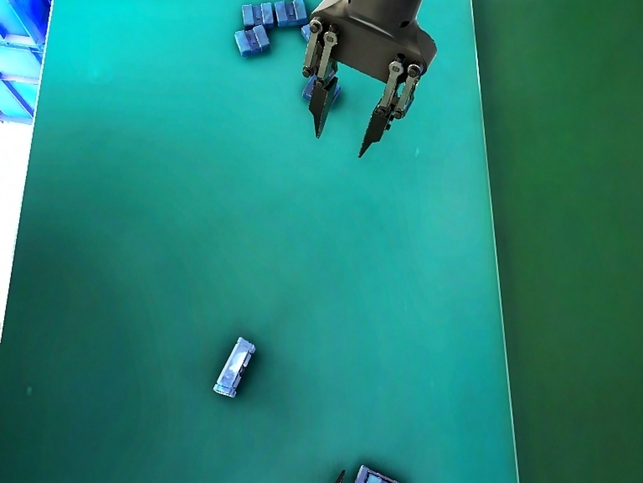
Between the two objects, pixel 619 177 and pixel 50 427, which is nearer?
pixel 50 427

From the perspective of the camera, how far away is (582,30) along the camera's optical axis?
2.054ft

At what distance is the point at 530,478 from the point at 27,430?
40.8cm

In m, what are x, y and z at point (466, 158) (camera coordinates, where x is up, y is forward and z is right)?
(0.078, 0.564, 0.137)

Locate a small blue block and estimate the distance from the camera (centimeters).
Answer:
[290,16], 59.5 centimeters

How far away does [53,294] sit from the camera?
509 mm

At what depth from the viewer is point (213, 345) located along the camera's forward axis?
50.2 centimetres

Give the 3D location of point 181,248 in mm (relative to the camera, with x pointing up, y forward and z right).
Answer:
(-6, 526, -123)

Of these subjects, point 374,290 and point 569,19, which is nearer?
point 374,290

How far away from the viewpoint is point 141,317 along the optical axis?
1.662 ft

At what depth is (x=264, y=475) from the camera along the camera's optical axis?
1.551ft

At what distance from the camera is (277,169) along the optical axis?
1.813 ft

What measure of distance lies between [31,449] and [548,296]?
452 millimetres

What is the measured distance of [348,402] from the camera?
49.2 centimetres

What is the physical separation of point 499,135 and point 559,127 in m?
0.062

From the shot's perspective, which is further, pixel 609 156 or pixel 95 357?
pixel 609 156

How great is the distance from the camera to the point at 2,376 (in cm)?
48.7

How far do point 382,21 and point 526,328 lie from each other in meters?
0.294
